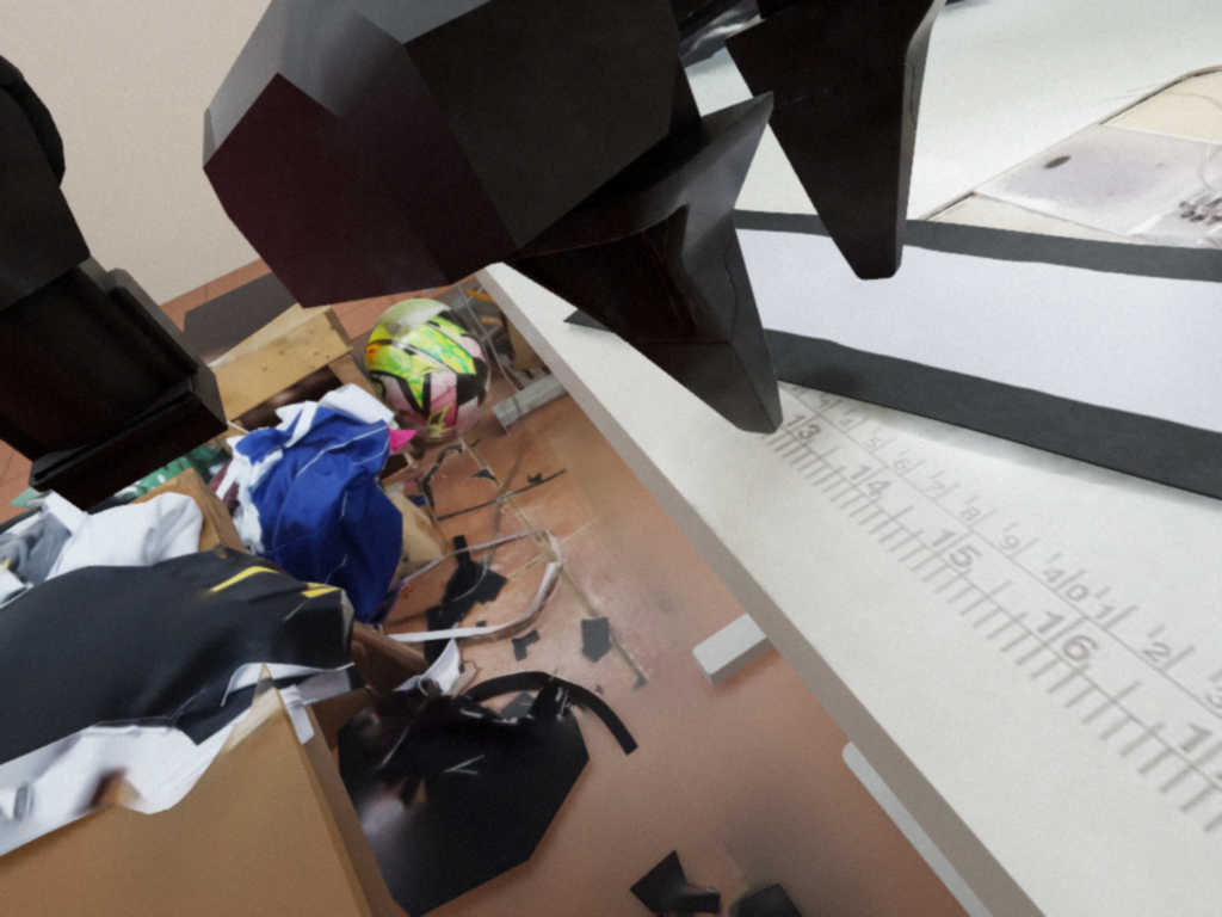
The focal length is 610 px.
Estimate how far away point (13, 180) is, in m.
0.186
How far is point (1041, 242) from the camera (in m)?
0.194
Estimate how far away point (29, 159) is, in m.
0.188
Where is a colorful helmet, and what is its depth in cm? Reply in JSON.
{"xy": [449, 389], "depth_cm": 130.9}
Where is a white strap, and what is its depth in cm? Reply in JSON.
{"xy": [426, 634], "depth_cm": 104.0}
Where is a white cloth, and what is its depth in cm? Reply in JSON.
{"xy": [144, 525], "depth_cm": 58.4}
